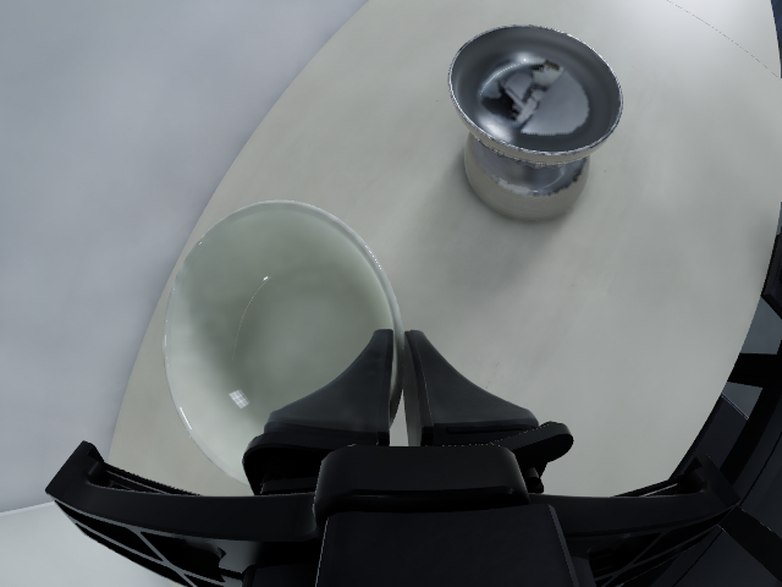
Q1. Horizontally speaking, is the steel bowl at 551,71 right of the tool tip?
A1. yes

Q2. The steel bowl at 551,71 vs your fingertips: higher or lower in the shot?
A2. higher

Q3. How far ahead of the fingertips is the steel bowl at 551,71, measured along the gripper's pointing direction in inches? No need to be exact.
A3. 8 in

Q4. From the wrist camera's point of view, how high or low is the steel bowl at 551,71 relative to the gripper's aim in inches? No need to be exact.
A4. 6 in up

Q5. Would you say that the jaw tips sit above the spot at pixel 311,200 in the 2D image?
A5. no

